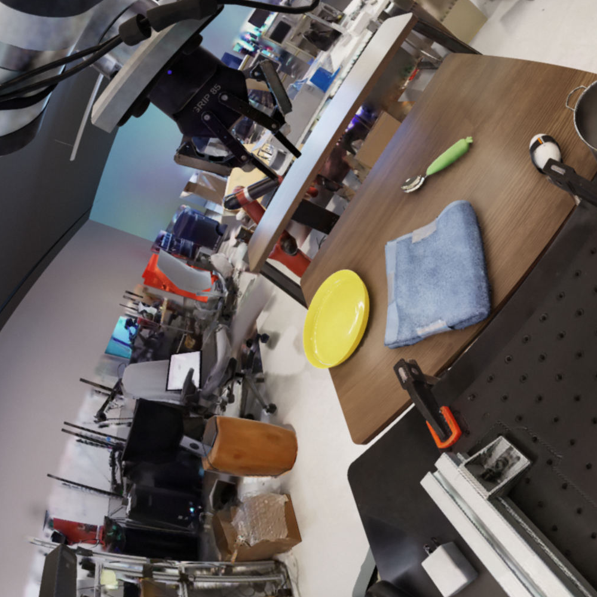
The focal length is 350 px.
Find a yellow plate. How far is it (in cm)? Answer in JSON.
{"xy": [346, 302], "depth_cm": 62.0}
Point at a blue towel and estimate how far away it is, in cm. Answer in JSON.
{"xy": [452, 299], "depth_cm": 38.9}
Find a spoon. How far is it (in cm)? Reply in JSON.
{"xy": [456, 149], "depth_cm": 45.6}
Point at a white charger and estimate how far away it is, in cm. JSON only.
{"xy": [450, 566], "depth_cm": 23.6}
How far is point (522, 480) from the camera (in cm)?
22.7
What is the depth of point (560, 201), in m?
0.30
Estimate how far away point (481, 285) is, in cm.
36.2
